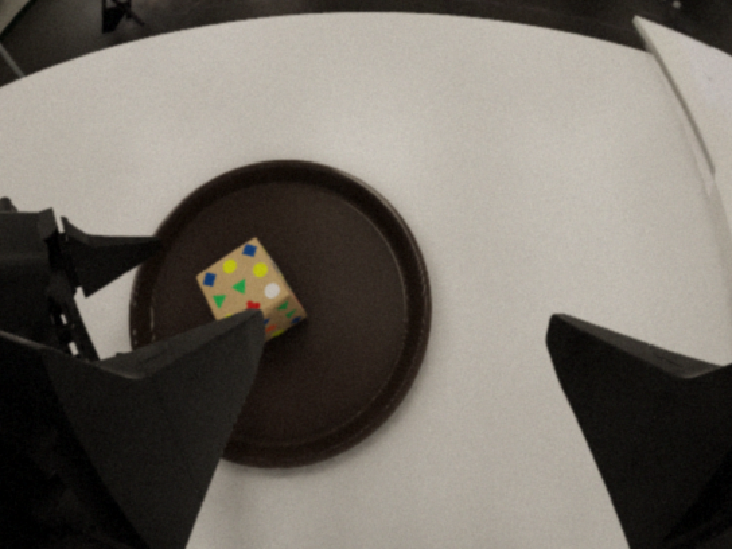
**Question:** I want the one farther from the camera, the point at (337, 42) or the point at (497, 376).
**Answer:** It would be the point at (337, 42).

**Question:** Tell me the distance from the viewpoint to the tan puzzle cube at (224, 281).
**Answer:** Maybe 0.258 m.

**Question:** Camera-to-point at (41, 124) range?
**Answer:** 0.413 m from the camera.

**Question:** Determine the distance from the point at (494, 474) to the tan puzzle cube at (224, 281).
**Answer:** Roughly 0.258 m in a straight line.

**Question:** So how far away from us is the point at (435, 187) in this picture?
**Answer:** 0.343 m, roughly.

